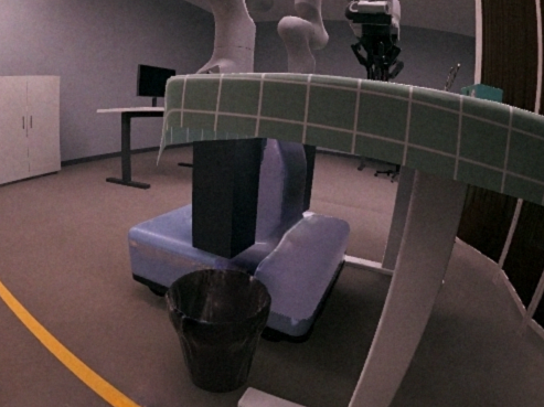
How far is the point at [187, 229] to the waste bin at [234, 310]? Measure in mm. 350
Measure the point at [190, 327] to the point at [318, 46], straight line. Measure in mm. 1173
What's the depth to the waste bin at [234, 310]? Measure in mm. 849
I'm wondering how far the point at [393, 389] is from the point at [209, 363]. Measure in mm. 424
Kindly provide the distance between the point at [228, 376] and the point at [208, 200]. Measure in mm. 476
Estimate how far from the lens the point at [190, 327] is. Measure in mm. 616
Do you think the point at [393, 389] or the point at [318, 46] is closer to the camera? point at [393, 389]
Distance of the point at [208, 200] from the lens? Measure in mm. 853
